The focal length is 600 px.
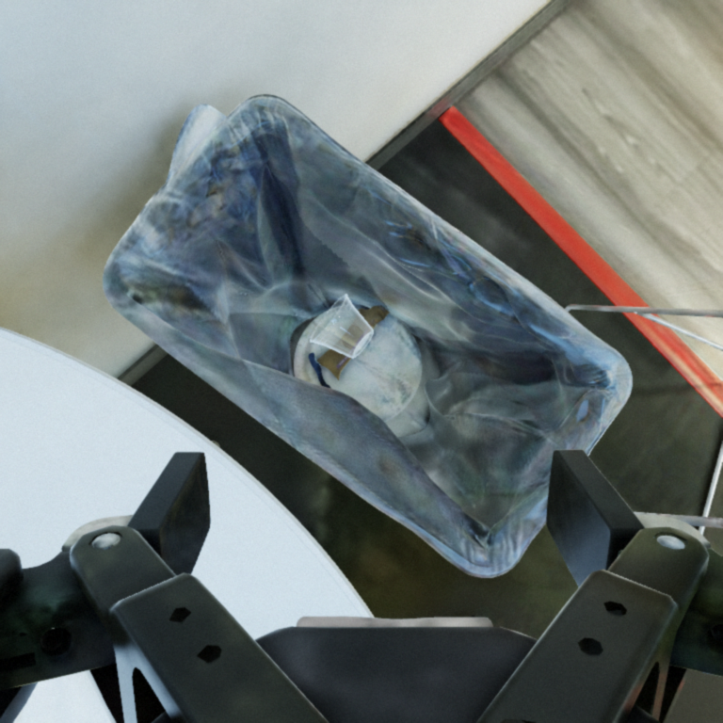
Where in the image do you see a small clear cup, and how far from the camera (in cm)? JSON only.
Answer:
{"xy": [340, 331], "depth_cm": 91.8}

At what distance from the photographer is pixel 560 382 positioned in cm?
67.4

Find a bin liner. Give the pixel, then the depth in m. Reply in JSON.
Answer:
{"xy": [229, 207], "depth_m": 0.643}

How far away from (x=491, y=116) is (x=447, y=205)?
0.26m

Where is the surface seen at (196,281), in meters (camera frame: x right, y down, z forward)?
(-0.185, -0.090, 0.671)

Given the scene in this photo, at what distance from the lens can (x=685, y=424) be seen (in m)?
1.42

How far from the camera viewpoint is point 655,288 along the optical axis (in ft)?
4.74

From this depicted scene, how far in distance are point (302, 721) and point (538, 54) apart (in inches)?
66.75

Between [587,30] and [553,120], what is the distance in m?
0.26

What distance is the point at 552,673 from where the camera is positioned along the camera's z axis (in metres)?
0.07

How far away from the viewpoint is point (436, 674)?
0.08m

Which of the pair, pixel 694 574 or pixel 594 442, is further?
pixel 594 442

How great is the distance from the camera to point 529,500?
1.987 feet

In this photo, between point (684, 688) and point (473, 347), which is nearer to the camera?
point (473, 347)

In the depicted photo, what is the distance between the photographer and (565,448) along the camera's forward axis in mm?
634

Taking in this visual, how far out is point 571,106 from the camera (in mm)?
1481

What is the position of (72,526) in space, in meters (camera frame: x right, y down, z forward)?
(-0.136, 0.078, 0.283)

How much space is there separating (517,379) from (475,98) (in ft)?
3.19
